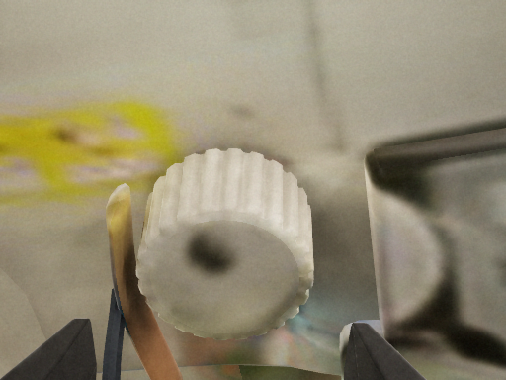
- How far to go forward till I'm level with the white ridged knob? Reply in plain English.
- Moving straight along its axis, the tool tip reaches the level of the white ridged knob after 0.8 in.
- Could you work out how far sideways the hand needs to shift to line up with the surface at (80, 53)? Reply in plain English.
- The TCP must translate sideways to align with the surface at (80, 53), by 1.2 in left.
- remaining gripper advance to the surface at (203, 153)? Reply in plain English.
- To be level with the surface at (203, 153), the gripper must still advance 1.8 in.
- Estimate the gripper-frame move that brings the fingertips to the surface at (321, 181). Reply in plain English.
- Measured from the fingertips in the gripper frame, the surface at (321, 181) lies 0.9 in right, 0.4 in up and 1.8 in forward.
- How far do I need to slide sideways to line up with the surface at (203, 153)? Reply in plain English.
- Measured sideways from the fingers, the position of the surface at (203, 153) is 0.2 in left.
- how much to move the arm left or right and up or down so it lines up with the white ridged knob
Reply in plain English.
- Aligning the claw with the white ridged knob in the end effector's frame takes 0.2 in left and 0.6 in up.
